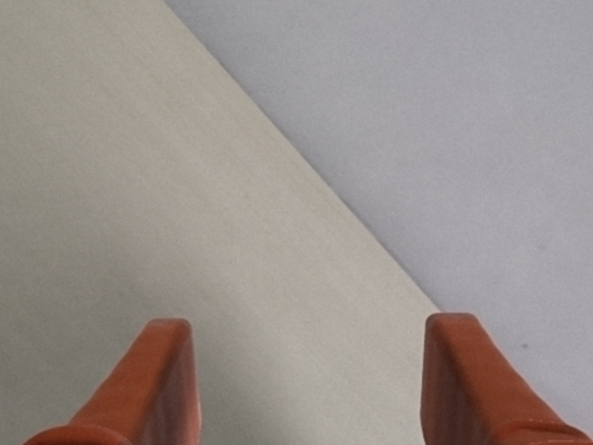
Which of these two is further from the camera: the surface at <518, 424>, the surface at <41, 74>? Answer: surface at <41, 74>
Which of these two is further from the camera: the surface at <408, 336>, the surface at <154, 195>? Answer: surface at <408, 336>
Which of these two is further from the camera: the surface at <31, 126>, the surface at <128, 441>? Answer: surface at <31, 126>
